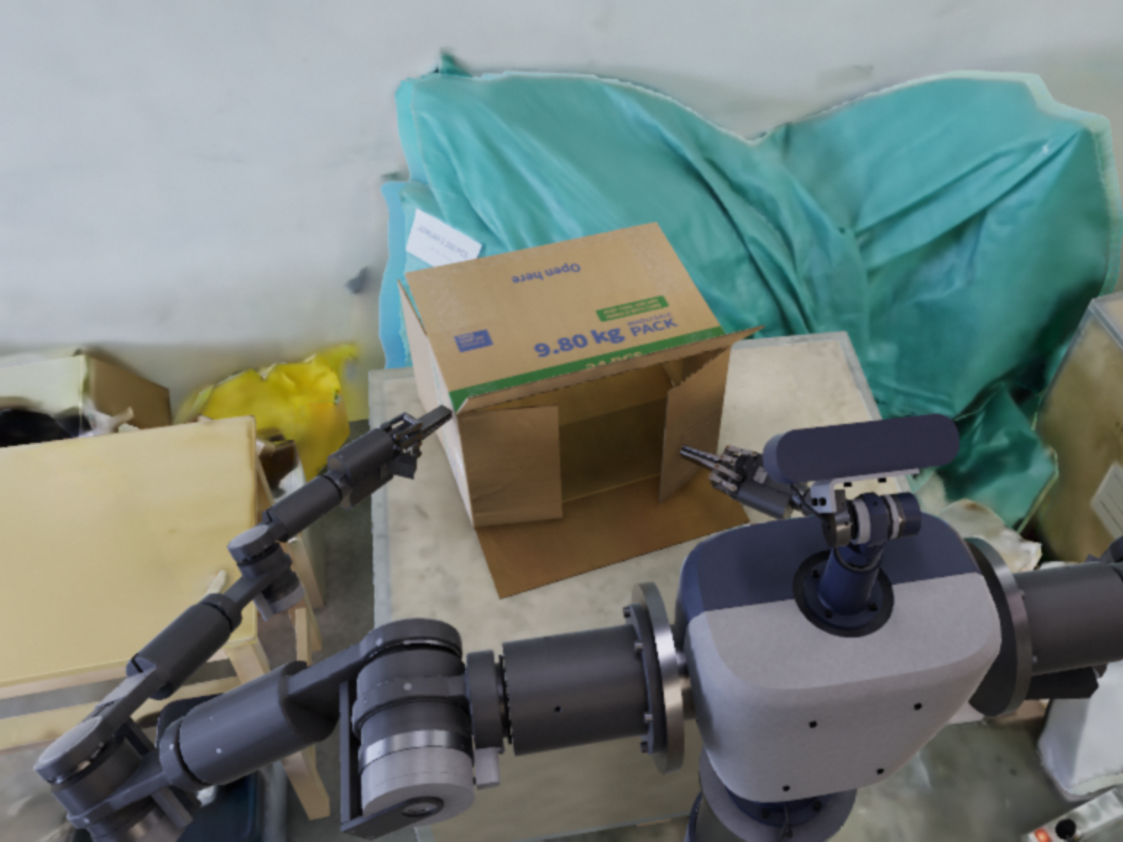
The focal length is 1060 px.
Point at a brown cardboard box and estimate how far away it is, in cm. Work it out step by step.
Pixel: (597, 455)
Edges: (556, 242), (649, 553)
Apparent size = √((649 − 556)² + (553 − 242)²) = 325 px
True size ≈ 53.9 cm
Distance = focal length × true size / apparent size = 1060 × 53.9 / 325 = 175.8 cm
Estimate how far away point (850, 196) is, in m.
2.260
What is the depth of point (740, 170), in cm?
219.2
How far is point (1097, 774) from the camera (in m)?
2.215
